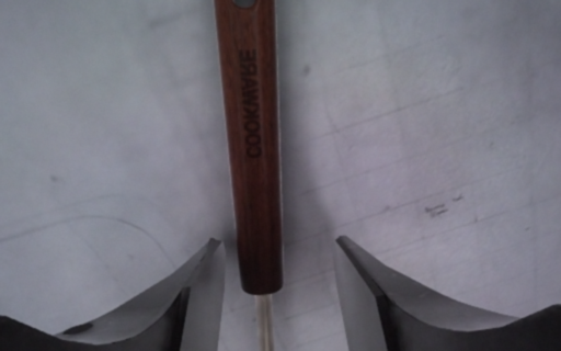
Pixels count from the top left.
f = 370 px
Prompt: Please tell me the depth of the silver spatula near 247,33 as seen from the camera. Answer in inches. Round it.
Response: 4 in

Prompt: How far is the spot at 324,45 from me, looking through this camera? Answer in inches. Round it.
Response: 5 in

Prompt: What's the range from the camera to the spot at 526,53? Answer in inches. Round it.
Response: 5 in

